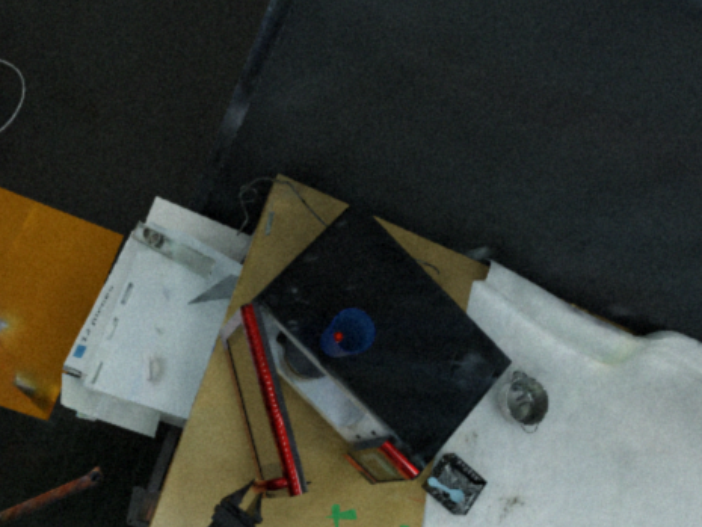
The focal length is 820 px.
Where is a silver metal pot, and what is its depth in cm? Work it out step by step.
Position in the image: (529, 397)
Edges: (501, 388), (544, 415)
Apparent size = √((544 - 501)² + (415 - 388)²) = 51 px
True size ≈ 13.0 cm
Distance = focal length × true size / apparent size = 820 × 13.0 / 51 = 209.0 cm
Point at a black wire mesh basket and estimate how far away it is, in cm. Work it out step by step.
Position in the image: (450, 458)
Edges: (439, 502), (469, 466)
Apparent size = √((469 - 439)² + (502 - 466)²) = 47 px
True size ≈ 11.2 cm
Distance = focal length × true size / apparent size = 820 × 11.2 / 47 = 195.4 cm
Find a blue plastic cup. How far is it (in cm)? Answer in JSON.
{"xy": [357, 334], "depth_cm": 159.0}
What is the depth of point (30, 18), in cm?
254.3
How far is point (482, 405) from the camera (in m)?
2.042
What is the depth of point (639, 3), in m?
1.213
